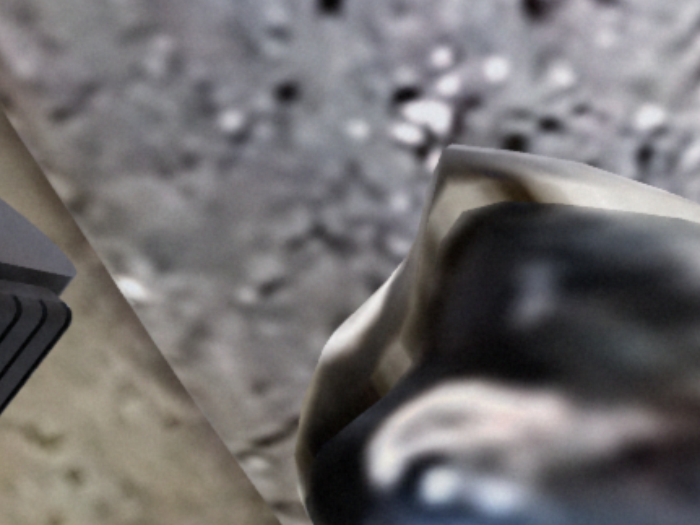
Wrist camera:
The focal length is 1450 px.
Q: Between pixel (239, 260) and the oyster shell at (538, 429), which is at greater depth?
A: pixel (239, 260)
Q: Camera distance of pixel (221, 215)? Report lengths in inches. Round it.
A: 6 inches
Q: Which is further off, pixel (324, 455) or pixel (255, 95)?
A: pixel (255, 95)
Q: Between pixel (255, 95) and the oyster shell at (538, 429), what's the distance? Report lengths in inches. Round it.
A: 3 inches
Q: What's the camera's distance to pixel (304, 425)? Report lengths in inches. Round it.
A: 3 inches
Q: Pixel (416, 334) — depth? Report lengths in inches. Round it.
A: 3 inches
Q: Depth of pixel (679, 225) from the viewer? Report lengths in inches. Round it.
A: 3 inches
